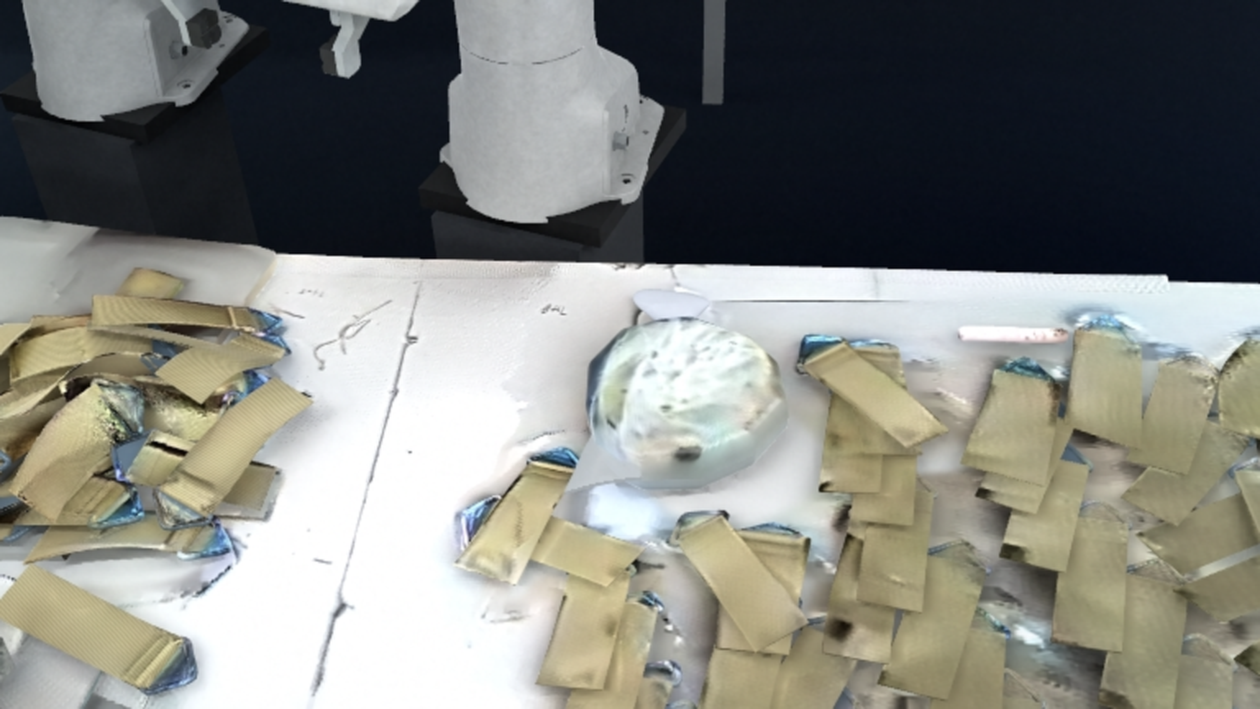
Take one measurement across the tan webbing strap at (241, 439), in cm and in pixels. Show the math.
Real size ≈ 13.4 cm
Edge pixels: (161, 528), (290, 387)
Apparent size = √((290 - 161)² + (528 - 387)²) = 191 px
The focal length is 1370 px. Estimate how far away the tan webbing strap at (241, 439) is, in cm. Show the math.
Distance from the camera = focal length × real size / apparent size = 1370 × 13.4 / 191 = 96.1 cm
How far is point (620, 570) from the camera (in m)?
0.865
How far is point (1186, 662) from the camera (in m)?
0.810
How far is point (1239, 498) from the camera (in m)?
0.911
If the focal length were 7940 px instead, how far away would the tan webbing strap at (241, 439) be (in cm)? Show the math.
Distance from the camera = focal length × real size / apparent size = 7940 × 13.4 / 191 = 557.0 cm
